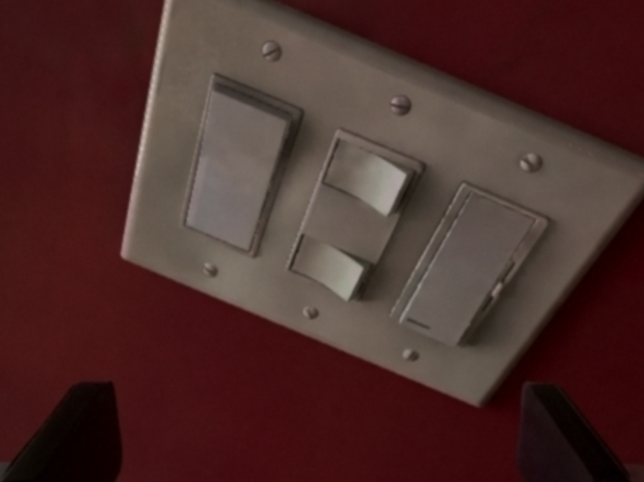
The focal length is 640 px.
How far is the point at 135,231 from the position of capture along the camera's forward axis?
0.263 meters

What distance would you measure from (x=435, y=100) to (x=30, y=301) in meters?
0.220

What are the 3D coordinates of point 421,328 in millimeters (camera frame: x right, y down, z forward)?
(39, 35, 248)

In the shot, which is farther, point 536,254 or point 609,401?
point 609,401

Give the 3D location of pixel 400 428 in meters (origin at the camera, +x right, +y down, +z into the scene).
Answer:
(0.037, 0.089, 0.297)

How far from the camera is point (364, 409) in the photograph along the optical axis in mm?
297

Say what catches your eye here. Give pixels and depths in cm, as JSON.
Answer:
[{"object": "light switch plate", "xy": [410, 109], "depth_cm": 21.2}]

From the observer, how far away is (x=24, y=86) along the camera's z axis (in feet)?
0.821

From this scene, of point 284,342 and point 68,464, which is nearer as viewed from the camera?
point 68,464

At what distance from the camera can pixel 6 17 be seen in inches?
9.35

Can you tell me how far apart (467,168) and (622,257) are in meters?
0.066

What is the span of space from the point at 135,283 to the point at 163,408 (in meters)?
0.079

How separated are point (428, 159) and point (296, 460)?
18.5cm

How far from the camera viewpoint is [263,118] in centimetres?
21.9

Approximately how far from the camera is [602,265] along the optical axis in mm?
232

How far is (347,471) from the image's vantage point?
322 mm

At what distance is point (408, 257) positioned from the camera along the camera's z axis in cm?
24.0

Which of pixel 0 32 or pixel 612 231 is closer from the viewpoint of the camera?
pixel 612 231
